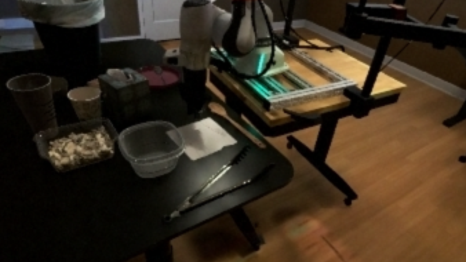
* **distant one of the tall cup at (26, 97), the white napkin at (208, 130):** the white napkin
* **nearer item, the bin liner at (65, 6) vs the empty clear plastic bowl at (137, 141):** the empty clear plastic bowl
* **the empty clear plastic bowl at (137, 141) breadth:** 155mm
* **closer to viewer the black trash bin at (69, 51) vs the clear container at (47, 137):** the clear container
